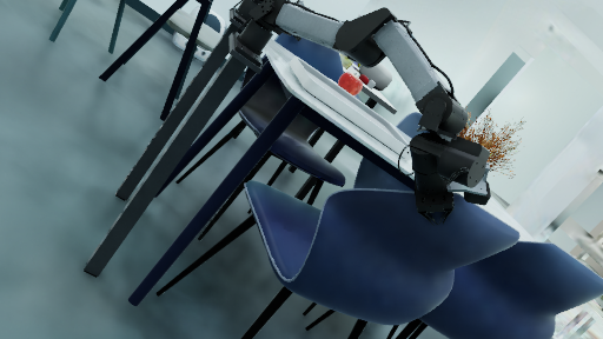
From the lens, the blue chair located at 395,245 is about 1.16m away.
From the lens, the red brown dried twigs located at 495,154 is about 1.85m away.
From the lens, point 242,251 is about 2.20m away.
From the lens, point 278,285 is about 2.16m away.
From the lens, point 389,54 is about 1.06m away.
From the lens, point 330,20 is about 1.18m away.
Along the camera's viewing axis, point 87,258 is 1.57m out.
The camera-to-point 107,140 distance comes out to 2.24m.
